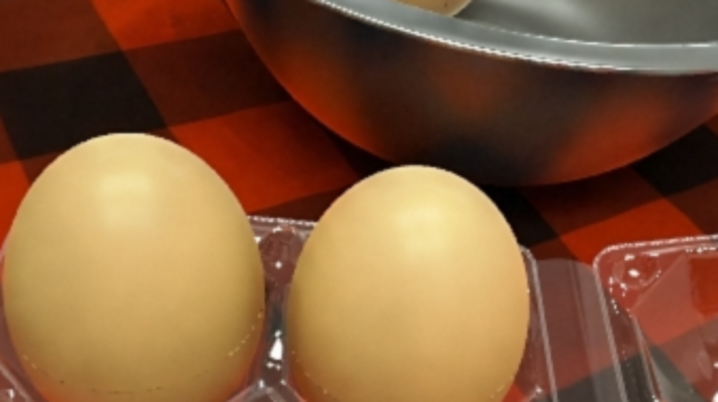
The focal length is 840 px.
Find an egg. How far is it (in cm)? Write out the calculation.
Position in the image: (96, 312)
Opposite edges: (2, 284), (264, 284)
Size in pixels = 264 - 2 = 262 px
Real size ≈ 4.1 cm
Depth = focal length * real size / size in pixels = 840 * 4.1 / 262 = 13.1 cm
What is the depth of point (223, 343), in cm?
13.9
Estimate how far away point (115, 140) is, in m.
0.13
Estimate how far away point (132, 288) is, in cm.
12.5
